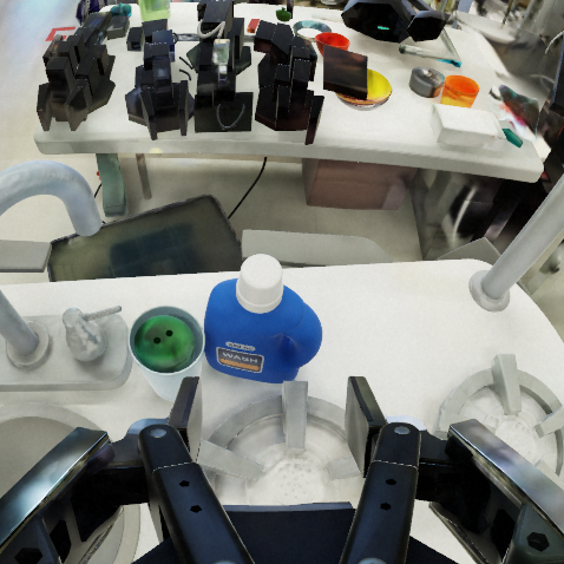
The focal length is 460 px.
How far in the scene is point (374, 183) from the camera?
148.3 centimetres

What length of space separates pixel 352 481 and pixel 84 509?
0.742 feet

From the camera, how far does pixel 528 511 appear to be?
0.09m

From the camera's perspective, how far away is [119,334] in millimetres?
323

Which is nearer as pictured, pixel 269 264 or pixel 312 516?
pixel 312 516

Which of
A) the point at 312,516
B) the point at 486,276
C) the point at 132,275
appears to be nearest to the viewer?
the point at 312,516

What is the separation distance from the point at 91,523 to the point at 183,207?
4.275ft

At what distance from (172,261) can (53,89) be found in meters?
0.59

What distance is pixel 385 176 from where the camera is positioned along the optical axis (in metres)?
1.46

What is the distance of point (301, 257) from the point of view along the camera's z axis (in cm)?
67.5

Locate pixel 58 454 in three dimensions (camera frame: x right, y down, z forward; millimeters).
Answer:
(-57, 45, 103)

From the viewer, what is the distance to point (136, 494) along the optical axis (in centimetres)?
11.5

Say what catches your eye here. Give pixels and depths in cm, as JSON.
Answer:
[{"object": "blue detergent bottle", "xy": [277, 342], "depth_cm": 27.9}, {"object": "tap knob", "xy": [79, 330], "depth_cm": 27.9}]

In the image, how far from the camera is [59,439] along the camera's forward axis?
32.0 cm

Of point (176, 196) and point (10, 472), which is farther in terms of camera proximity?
point (176, 196)

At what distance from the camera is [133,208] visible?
150.4 centimetres

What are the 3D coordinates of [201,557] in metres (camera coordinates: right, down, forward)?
(-0.014, 0.049, 0.072)
